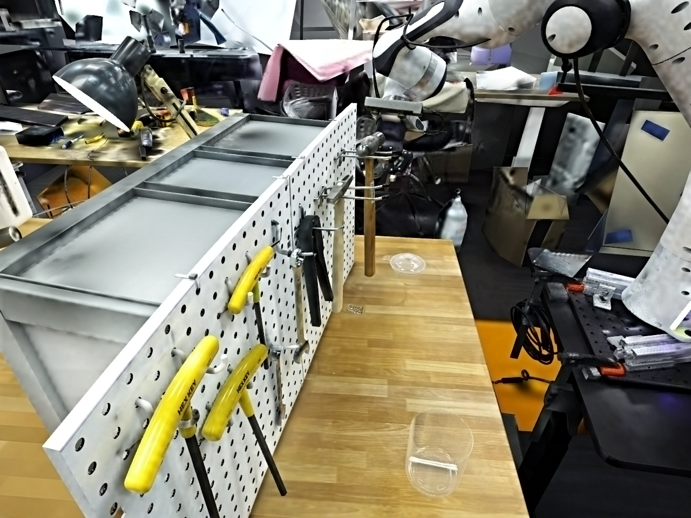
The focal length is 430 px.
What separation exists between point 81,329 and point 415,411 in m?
0.547

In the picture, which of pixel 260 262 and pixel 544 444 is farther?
pixel 544 444

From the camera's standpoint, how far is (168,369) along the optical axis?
34.5 centimetres

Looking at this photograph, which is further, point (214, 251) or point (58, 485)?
point (58, 485)

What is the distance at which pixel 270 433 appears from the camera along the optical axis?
2.103 feet

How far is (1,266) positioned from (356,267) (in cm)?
78.8

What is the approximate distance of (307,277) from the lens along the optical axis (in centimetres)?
66.5

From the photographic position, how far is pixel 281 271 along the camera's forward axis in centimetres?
59.7

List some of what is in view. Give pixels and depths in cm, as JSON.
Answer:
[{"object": "wooden handled hammer", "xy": [336, 244], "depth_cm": 75.7}, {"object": "black pliers", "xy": [314, 265], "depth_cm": 66.2}, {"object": "desk lamp", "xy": [113, 76], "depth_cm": 79.8}, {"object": "clear plastic container", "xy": [438, 462], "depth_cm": 56.3}]

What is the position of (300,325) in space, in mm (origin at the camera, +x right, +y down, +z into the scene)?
(-65, 96, 615)

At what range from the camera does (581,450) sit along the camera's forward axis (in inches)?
58.83

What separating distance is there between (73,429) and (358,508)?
1.556ft

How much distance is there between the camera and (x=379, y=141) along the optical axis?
800mm

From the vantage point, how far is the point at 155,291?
15.36 inches

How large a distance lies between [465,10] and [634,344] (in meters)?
0.687

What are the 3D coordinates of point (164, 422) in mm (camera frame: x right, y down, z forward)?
(-122, 111, 287)

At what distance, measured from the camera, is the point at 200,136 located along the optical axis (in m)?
0.715

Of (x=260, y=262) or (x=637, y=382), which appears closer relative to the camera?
(x=260, y=262)
